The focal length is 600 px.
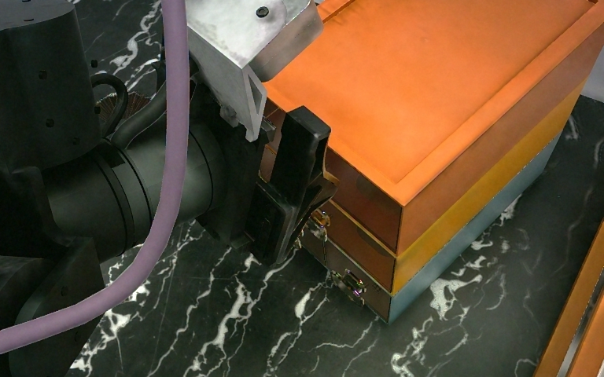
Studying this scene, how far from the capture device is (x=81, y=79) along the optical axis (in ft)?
0.777

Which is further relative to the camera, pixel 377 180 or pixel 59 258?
pixel 377 180

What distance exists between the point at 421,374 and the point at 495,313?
8.9 centimetres

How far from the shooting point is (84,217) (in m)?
0.255

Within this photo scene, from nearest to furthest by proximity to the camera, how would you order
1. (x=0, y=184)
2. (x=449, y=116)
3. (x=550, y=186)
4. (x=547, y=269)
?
1. (x=0, y=184)
2. (x=449, y=116)
3. (x=547, y=269)
4. (x=550, y=186)

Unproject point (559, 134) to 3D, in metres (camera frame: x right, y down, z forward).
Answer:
(0.238, -0.050, 0.552)

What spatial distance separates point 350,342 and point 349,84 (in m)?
0.246

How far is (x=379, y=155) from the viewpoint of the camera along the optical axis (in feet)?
1.239

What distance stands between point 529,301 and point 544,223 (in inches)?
3.32

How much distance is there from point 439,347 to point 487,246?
11.3 centimetres

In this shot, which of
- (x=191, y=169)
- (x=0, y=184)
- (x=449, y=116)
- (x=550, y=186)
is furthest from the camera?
(x=550, y=186)

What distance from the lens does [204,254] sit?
595 millimetres

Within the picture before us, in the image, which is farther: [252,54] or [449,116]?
[449,116]

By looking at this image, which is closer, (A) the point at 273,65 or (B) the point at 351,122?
(A) the point at 273,65

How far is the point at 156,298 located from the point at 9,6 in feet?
1.252

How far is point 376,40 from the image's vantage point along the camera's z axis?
16.90 inches

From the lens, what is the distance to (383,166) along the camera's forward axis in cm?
37.3

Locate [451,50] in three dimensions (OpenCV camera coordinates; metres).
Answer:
(0.105, -0.097, 0.419)

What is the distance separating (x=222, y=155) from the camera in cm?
30.1

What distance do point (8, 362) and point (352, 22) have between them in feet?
1.092

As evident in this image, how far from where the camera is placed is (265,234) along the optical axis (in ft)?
1.092

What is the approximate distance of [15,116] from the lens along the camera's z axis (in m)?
0.214

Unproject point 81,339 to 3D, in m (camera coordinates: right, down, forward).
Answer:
(-0.083, 0.057, 0.224)
